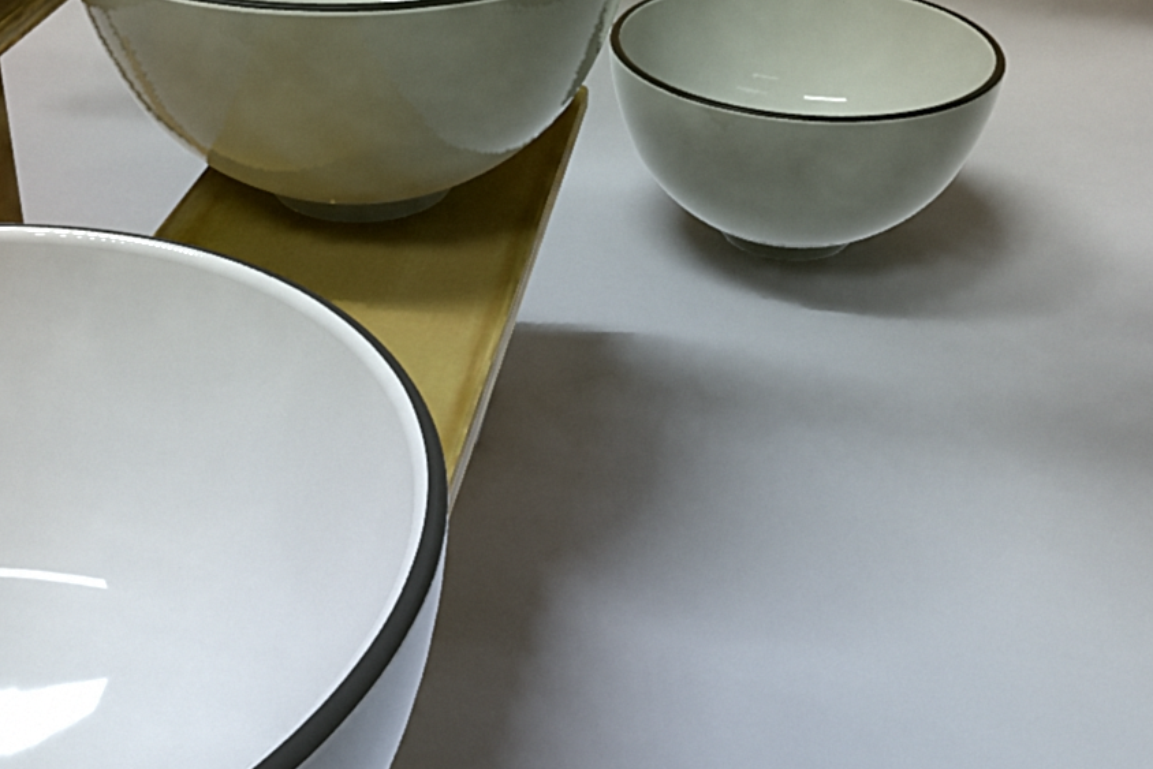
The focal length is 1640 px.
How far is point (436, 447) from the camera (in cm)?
16.4
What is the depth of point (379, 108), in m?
0.299
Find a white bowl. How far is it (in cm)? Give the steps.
Position in the image: (731, 130)
Edge pixels: (622, 119), (988, 119)
Size in pixels = 988 - 622 = 366 px
True size ~ 10.1 cm
Distance = focal length * true size / size in pixels = 1640 * 10.1 / 366 = 45.3 cm
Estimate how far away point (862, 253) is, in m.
0.498
